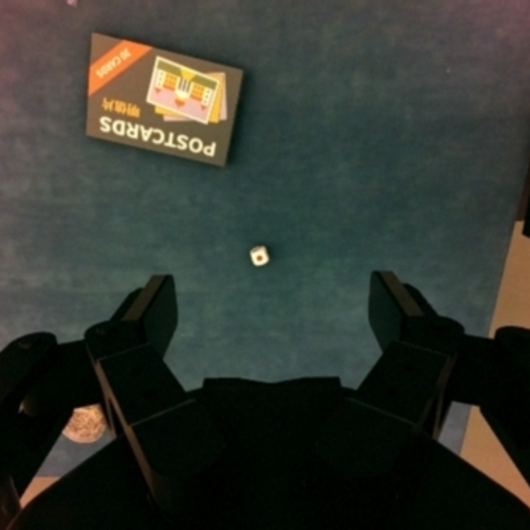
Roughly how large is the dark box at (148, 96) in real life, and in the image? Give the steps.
Physical size ≈ 14.6 cm
Edge pixels: (88, 83), (235, 117)
Size in pixels = √((235 − 88)² + (117 − 83)²) = 151 px
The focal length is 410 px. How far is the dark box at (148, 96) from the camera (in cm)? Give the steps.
Distance from the camera = focal length × physical size / size in pixels = 410 × 14.6 / 151 = 39.6 cm
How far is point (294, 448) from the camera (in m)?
0.073
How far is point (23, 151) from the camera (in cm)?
44.1
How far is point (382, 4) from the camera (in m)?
0.376
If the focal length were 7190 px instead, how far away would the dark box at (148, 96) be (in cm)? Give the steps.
Distance from the camera = focal length × physical size / size in pixels = 7190 × 14.6 / 151 = 695.2 cm
